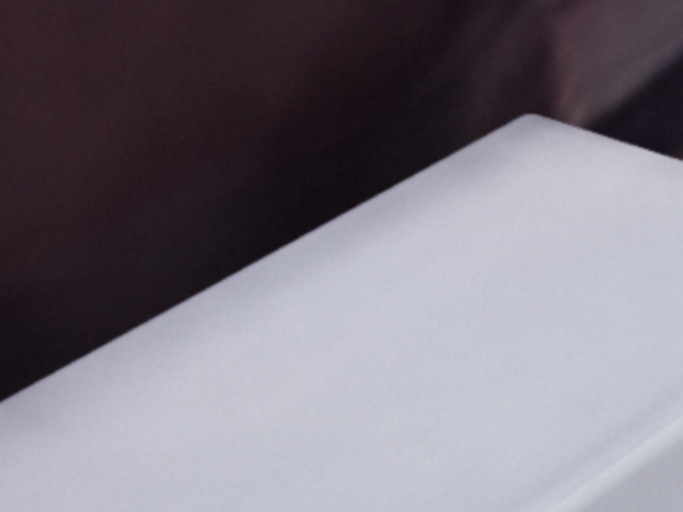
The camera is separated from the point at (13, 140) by 0.329 meters.
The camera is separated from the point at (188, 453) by 0.314 meters.
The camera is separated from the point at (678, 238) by 0.352 meters.
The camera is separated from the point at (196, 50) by 0.345 meters.
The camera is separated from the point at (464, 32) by 0.385 meters.
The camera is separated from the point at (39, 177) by 0.335 meters.
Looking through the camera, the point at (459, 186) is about 0.370 meters away.
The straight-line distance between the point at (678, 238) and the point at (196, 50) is 0.068 meters.
